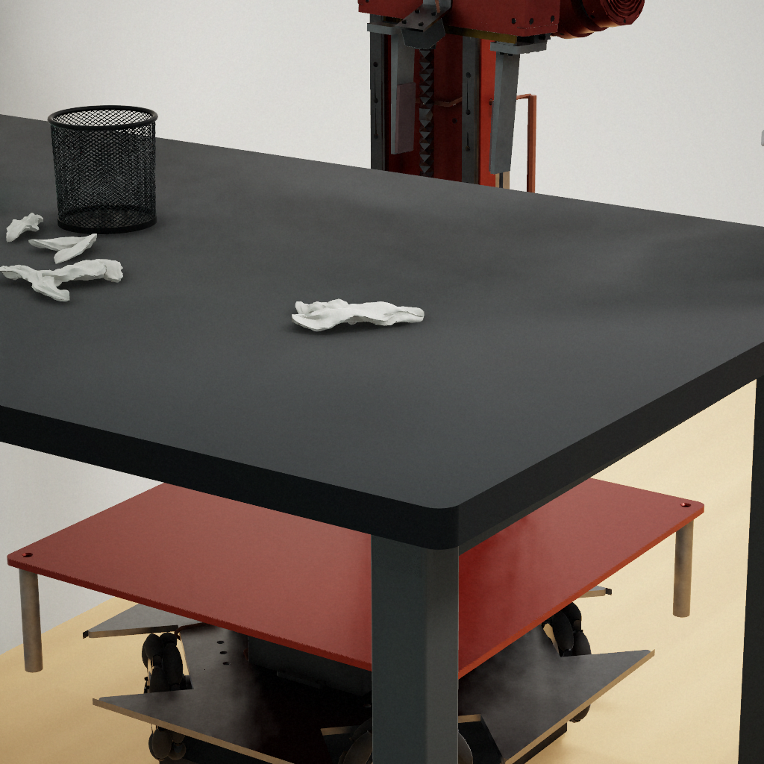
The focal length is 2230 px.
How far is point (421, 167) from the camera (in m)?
2.456
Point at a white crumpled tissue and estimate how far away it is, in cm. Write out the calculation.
Location: (377, 311)
Endpoints: (291, 317), (422, 310)
Apparent span = √((422 - 291)² + (317 - 310)²) = 131 px
Real span ≈ 9.6 cm
Depth = focal length × real span / apparent span = 2230 × 9.6 / 131 = 163.4 cm
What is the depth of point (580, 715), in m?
2.540
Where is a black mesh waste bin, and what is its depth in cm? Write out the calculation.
Location: (114, 217)
Endpoints: (54, 169), (155, 169)
Apparent span = 155 - 54 = 101 px
Real span ≈ 8.3 cm
Depth = focal length × real span / apparent span = 2230 × 8.3 / 101 = 183.3 cm
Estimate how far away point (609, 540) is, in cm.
244.7
